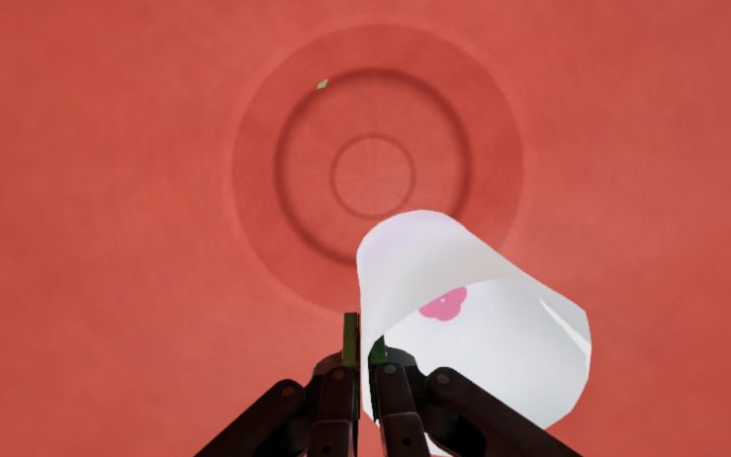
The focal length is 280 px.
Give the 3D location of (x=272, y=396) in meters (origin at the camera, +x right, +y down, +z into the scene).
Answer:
(-0.034, 0.061, 0.100)

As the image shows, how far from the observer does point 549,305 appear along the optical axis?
0.461 feet

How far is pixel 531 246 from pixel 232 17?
0.220m

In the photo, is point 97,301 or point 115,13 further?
point 97,301

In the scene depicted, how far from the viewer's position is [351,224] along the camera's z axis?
0.308m

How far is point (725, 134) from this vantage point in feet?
0.325

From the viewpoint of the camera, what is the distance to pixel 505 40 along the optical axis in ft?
0.505

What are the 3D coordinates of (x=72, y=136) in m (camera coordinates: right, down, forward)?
(-0.102, -0.032, 0.097)

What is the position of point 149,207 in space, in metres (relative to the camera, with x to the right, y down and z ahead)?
(-0.106, -0.010, 0.137)

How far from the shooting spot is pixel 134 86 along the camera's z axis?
11.0 centimetres

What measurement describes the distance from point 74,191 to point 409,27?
0.192 meters

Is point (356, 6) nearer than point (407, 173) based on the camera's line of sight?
Yes

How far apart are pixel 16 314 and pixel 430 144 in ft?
0.941

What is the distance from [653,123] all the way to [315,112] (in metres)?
0.238

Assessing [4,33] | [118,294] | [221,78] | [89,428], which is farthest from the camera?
[221,78]

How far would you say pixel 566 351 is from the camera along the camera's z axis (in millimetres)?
128

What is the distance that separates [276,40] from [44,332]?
0.168m

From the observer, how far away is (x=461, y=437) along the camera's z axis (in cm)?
10.3

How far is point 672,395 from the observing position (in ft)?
0.367

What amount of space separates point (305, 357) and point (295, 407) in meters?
0.100

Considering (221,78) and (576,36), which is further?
(221,78)

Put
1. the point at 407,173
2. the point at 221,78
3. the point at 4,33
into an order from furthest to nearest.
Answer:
the point at 407,173 > the point at 221,78 > the point at 4,33

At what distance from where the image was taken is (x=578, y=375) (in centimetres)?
12.2
